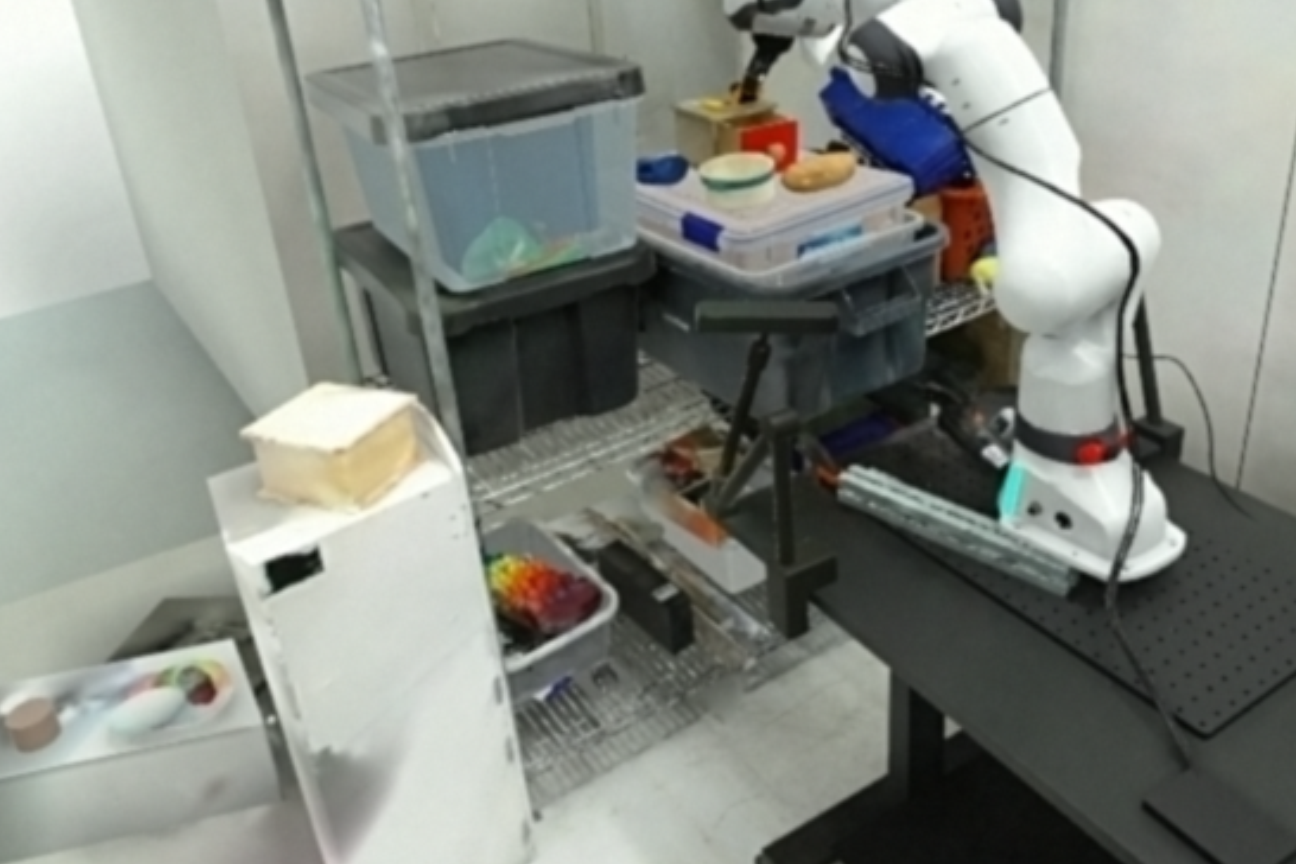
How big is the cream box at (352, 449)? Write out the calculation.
Real size: about 26.0 cm
Edges: (239, 436), (427, 459)
Size in the image = sqrt((427 - 239)^2 + (459 - 436)^2) = 189 px
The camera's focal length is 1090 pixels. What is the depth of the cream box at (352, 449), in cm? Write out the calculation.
Depth = focal length * real size / size in the image = 1090 * 26.0 / 189 = 149.9 cm
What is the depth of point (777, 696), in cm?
219.3
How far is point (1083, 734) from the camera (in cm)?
112.8
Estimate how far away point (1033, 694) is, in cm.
118.3
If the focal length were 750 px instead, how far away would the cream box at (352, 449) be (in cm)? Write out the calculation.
Depth = focal length * real size / size in the image = 750 * 26.0 / 189 = 103.2 cm
